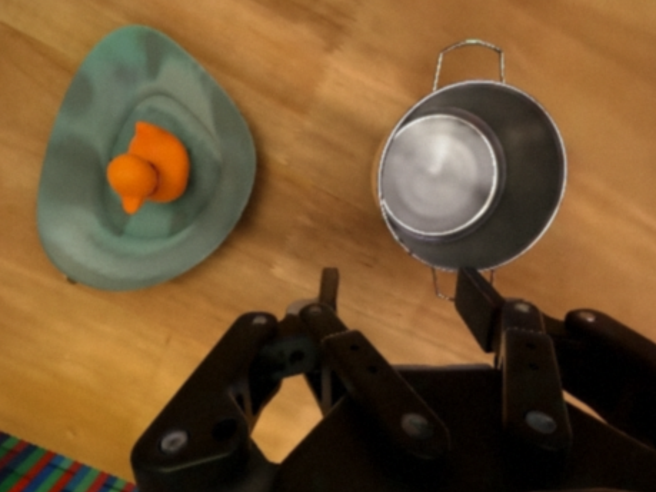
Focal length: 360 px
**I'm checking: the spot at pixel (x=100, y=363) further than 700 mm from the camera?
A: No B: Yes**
A

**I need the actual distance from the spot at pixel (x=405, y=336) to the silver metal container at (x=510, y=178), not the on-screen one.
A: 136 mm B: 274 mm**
A

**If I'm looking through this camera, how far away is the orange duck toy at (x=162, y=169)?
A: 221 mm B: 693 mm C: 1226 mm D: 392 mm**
A

